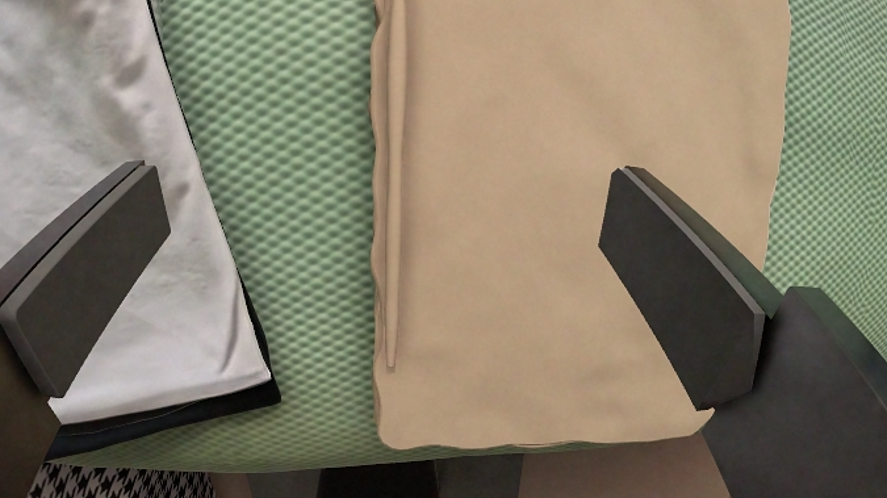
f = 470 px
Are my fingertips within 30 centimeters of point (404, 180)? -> Yes
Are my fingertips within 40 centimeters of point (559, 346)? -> Yes
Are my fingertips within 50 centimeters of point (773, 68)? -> Yes
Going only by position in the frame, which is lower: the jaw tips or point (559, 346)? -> Point (559, 346)
